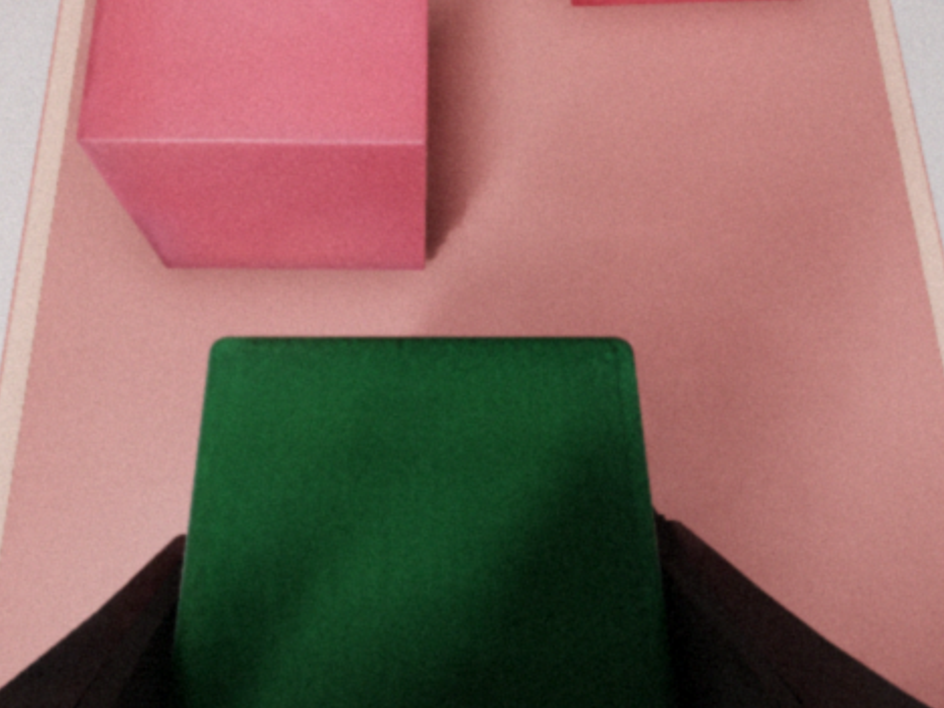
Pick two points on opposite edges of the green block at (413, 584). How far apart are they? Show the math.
Physical size ≈ 4.8 cm
Opposite edges: (180, 584), (661, 584)
Size in the image = 661 - 180 = 481 px
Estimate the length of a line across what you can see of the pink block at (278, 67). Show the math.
Physical size ≈ 5.9 cm
Opposite edges: (87, 65), (427, 70)
Size in the image = sqrt((427 - 87)^2 + (70 - 65)^2) = 340 px
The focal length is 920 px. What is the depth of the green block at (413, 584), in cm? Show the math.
Depth = focal length * physical size / size in the image = 920 * 4.8 / 481 = 9.2 cm
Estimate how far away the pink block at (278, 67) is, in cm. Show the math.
Depth = focal length * physical size / size in the image = 920 * 5.9 / 340 = 16.0 cm
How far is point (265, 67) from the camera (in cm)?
15.9
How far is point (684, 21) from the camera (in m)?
0.234
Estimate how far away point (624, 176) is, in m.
0.218
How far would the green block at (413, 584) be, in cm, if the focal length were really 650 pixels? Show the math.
Depth = focal length * physical size / size in the image = 650 * 4.8 / 481 = 6.5 cm
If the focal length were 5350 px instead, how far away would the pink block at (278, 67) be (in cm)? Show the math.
Depth = focal length * physical size / size in the image = 5350 * 5.9 / 340 = 92.8 cm
